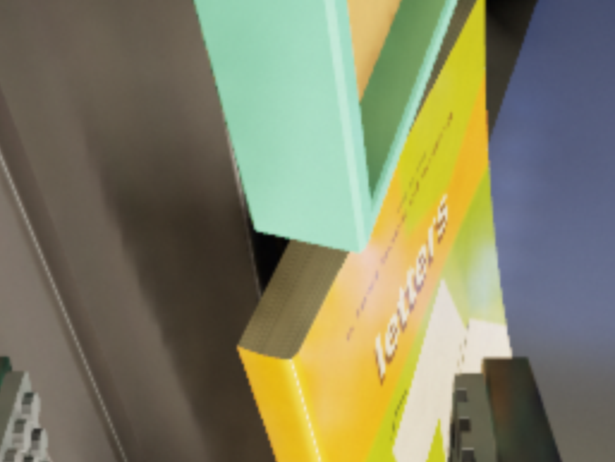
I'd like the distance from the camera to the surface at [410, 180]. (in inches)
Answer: 9.8
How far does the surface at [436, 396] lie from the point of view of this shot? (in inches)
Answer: 12.1
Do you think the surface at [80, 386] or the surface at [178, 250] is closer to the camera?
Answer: surface at [178, 250]
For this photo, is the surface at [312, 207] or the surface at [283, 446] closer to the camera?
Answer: surface at [312, 207]
